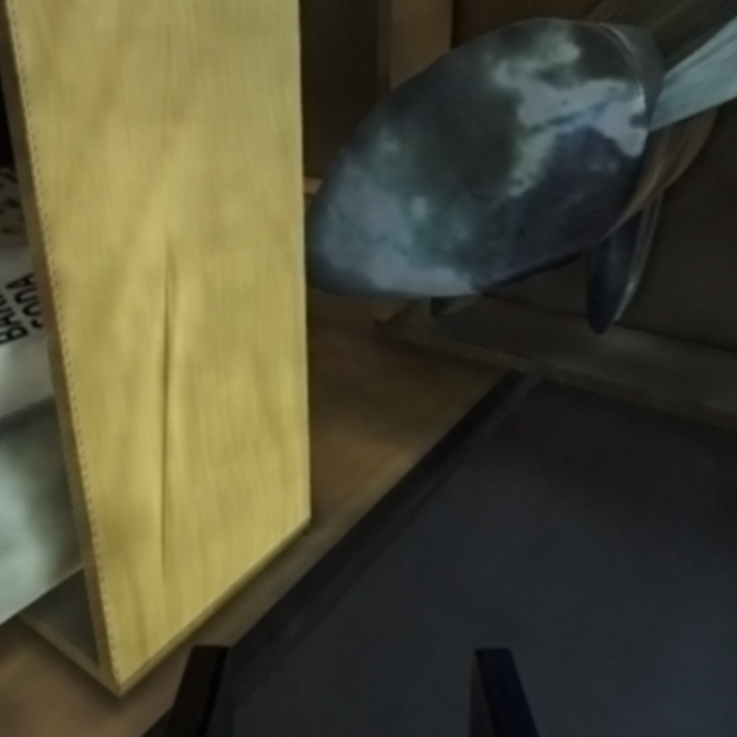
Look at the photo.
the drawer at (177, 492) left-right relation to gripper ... Left
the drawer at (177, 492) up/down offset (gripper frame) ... 15mm down
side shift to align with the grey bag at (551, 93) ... 79mm right
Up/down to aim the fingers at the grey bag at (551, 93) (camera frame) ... Up
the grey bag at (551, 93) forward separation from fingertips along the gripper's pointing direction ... 172mm
